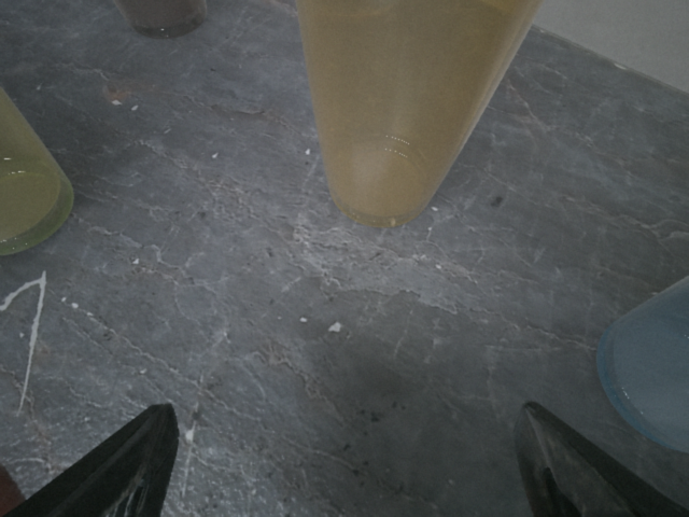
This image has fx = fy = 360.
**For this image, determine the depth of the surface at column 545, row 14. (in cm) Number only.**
29

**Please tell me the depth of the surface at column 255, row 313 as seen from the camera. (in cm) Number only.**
18

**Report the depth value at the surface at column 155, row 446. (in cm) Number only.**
8

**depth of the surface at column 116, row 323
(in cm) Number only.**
18

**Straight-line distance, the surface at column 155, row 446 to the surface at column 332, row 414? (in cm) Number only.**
9

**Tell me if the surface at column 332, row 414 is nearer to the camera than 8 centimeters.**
no

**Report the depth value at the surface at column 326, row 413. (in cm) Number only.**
16

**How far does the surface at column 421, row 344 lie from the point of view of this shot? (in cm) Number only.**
17

